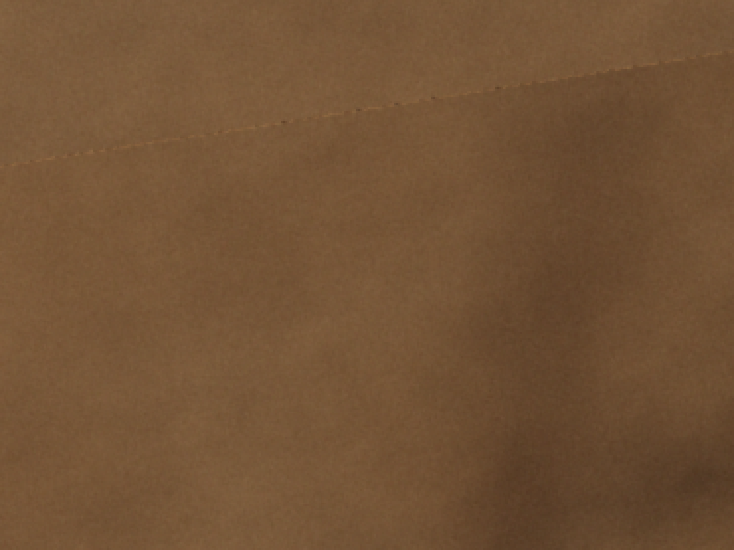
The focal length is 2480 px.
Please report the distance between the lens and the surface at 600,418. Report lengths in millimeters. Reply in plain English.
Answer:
It's roughly 1110 millimetres from the lens.
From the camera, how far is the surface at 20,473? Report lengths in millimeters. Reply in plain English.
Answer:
The depth is 1009 millimetres.
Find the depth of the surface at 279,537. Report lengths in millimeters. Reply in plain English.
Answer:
About 1092 millimetres from the camera.
